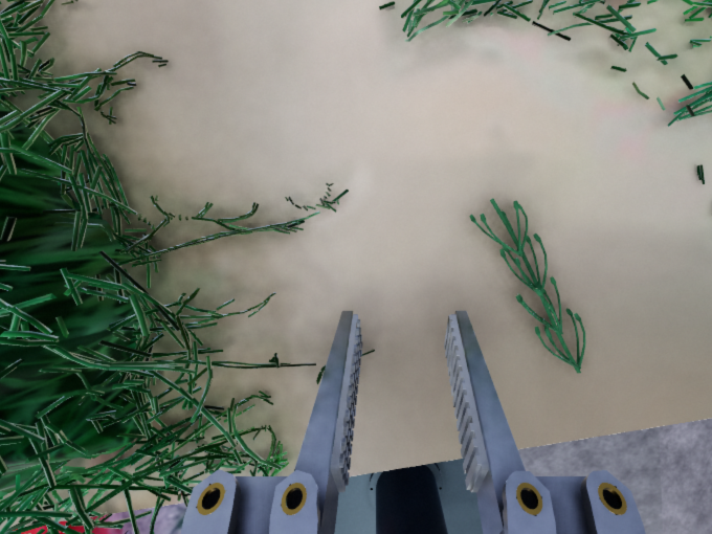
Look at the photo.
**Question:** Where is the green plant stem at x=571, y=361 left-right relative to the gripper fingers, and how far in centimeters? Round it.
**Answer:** right by 10 cm

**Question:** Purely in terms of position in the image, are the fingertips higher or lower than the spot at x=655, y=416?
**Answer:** higher

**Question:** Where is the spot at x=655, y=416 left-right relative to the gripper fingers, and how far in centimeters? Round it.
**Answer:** right by 16 cm

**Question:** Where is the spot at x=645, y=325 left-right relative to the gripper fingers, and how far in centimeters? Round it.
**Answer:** right by 15 cm

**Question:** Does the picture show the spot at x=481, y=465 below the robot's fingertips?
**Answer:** yes

